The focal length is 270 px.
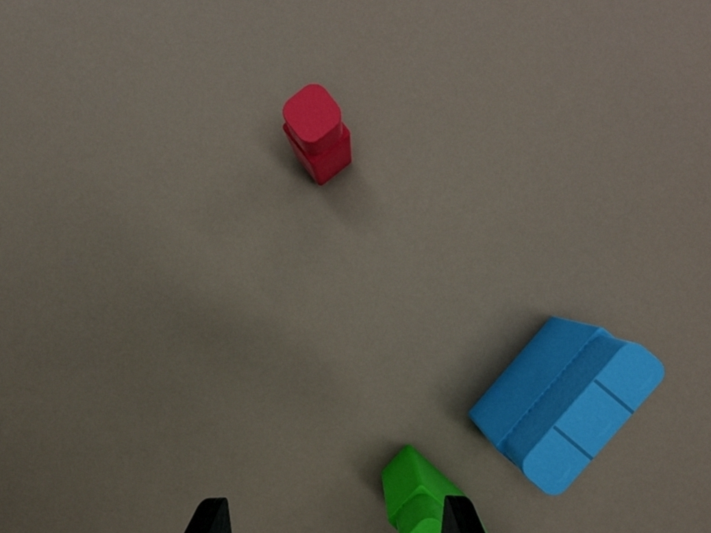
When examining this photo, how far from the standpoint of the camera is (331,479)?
0.193m

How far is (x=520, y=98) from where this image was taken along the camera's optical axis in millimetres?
202

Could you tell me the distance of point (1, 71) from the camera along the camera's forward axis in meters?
0.202

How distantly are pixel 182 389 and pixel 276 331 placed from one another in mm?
82

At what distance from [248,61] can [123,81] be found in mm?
94

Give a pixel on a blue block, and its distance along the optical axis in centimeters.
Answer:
(579, 416), 14.0 centimeters

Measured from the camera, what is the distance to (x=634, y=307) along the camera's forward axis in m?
0.197

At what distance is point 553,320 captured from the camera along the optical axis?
0.192 meters

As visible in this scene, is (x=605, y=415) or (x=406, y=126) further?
(x=406, y=126)

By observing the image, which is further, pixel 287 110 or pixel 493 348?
pixel 493 348

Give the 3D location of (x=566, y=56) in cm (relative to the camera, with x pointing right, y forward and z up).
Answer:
(14.9, 20.3, 14.8)

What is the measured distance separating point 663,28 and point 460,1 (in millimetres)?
143

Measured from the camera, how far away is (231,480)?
0.631 ft

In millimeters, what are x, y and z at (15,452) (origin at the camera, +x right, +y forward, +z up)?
(-255, 193, -139)

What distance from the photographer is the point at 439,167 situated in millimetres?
200

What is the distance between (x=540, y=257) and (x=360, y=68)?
0.187 metres

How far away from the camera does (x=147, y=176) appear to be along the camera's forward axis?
0.200 m

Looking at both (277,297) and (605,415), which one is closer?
(605,415)
